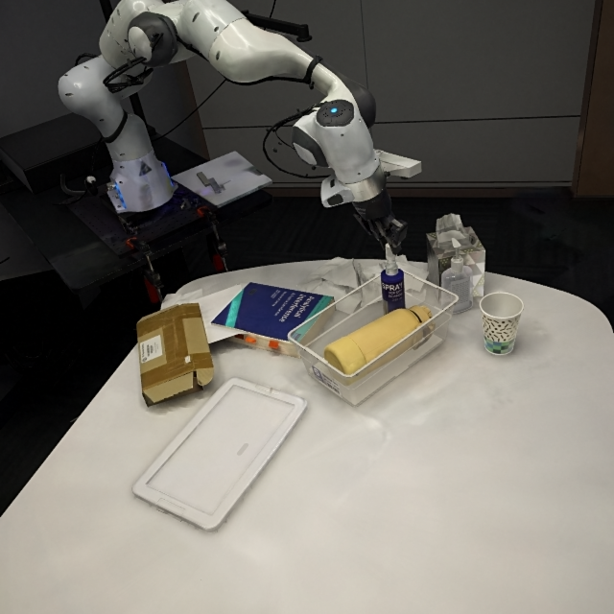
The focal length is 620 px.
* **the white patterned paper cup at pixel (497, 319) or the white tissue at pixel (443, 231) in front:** white patterned paper cup
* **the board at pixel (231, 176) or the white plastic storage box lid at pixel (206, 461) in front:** white plastic storage box lid
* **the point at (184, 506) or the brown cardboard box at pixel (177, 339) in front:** point at (184, 506)
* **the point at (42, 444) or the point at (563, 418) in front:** point at (563, 418)
